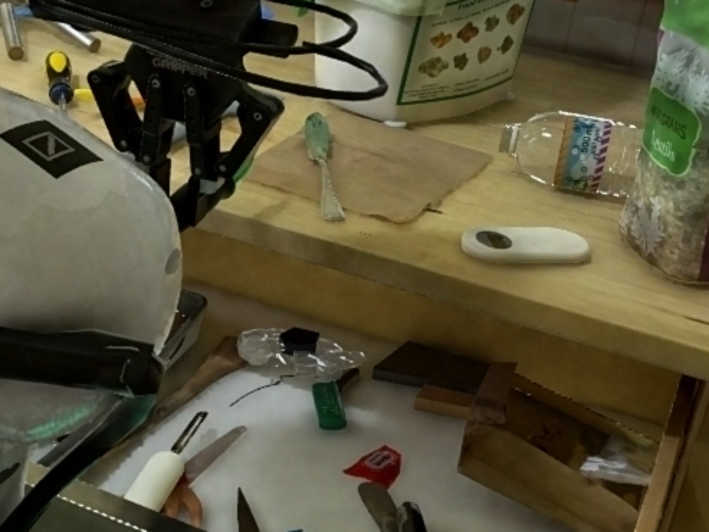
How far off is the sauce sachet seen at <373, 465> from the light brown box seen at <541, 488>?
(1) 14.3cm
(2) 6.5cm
1
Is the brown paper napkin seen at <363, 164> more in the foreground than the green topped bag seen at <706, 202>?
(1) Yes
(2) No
2
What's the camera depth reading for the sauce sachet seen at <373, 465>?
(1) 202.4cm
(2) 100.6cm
2
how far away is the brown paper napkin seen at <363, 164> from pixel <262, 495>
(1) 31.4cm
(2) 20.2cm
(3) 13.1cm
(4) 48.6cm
1
